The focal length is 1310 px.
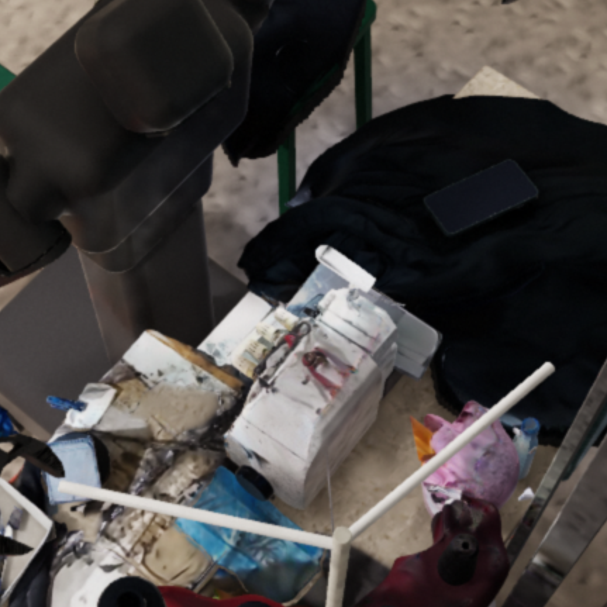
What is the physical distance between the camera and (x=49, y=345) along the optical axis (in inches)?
98.12

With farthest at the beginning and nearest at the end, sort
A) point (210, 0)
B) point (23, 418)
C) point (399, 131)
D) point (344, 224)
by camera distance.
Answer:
point (23, 418) → point (399, 131) → point (344, 224) → point (210, 0)

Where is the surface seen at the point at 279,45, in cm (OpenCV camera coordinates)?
(-4.3, -46.7, 237.2)

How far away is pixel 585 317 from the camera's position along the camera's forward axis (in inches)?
73.17

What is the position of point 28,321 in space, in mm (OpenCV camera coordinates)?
(-531, 36, 2514)

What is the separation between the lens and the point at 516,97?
2115mm

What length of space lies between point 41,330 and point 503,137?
987 millimetres

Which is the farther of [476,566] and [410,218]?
[410,218]

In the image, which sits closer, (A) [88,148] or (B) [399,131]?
(A) [88,148]

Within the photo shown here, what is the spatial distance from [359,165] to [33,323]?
82.7cm

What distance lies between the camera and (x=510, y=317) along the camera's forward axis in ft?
6.16

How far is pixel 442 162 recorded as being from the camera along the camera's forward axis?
199.2 centimetres

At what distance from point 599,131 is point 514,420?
522 millimetres

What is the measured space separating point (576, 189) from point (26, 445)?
893 millimetres

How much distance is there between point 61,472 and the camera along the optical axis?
1623 millimetres

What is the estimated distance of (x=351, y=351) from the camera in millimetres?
1714

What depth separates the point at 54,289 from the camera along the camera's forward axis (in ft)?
8.35
